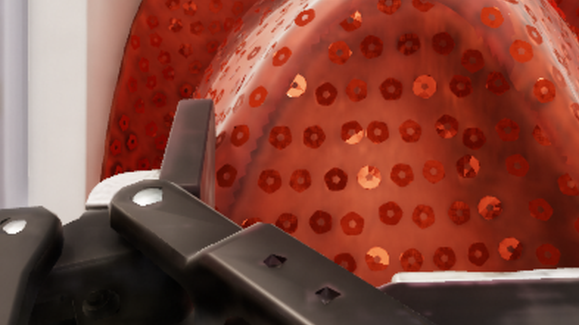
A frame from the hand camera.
distance from camera to the spot at pixel (367, 105) - 6.1 inches
camera depth of the spot at pixel (348, 159) - 6.1 inches
the spot at pixel (395, 68) vs the spot at pixel (123, 147) nearer - the spot at pixel (395, 68)
shallower of the spot at pixel (298, 81) and the spot at pixel (167, 125) - the spot at pixel (298, 81)
lens-to-spot at pixel (478, 274) distance - 4.0 inches
